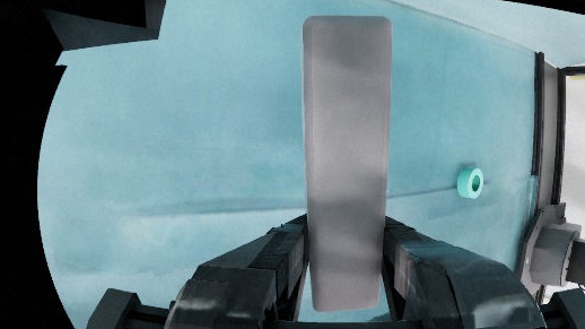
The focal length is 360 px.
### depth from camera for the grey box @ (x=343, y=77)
roughly 12.3 cm

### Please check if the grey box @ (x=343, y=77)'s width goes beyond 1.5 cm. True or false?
true

